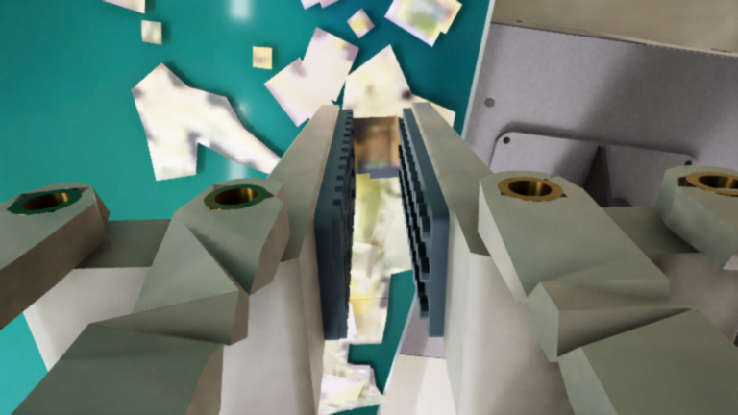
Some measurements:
Between the surface at (593,4) and the cream angular scrap at (343,397), the distance is 85 cm.
Ranking the cream angular scrap at (343,397) and the surface at (453,34) by depth, the farther comes out as the cream angular scrap at (343,397).
As far as I can tell, the surface at (140,96) is 12 cm from the camera.
From where the picture was taken, the surface at (419,411) is about 121 cm away.
The estimated depth of the surface at (593,4) from the camera is 80 cm.
Between the surface at (260,262) and the surface at (381,344), the more distant from the lens is the surface at (381,344).
The scene depth at the surface at (733,213) is 4 cm.
The direct distance between the surface at (733,213) and the surface at (381,344) works out to 12 cm.
